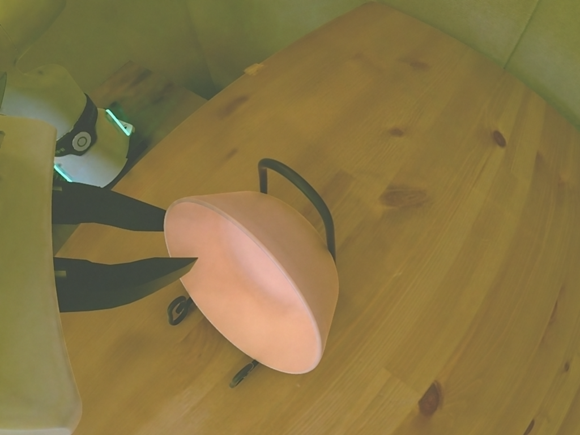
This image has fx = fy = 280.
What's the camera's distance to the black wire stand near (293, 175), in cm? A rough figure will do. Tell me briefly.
11 cm, roughly.

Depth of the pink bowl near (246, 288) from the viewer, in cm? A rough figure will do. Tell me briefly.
Its depth is about 22 cm.

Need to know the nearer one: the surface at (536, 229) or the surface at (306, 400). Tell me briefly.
The surface at (306, 400) is closest.

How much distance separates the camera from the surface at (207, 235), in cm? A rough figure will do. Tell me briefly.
Around 20 cm.

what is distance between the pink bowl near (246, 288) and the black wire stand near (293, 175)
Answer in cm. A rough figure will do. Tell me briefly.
14 cm or so.

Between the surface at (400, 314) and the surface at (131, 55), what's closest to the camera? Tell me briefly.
The nearer one is the surface at (400, 314).

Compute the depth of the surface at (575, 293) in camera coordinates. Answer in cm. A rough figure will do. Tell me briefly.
Somewhere near 20 cm.

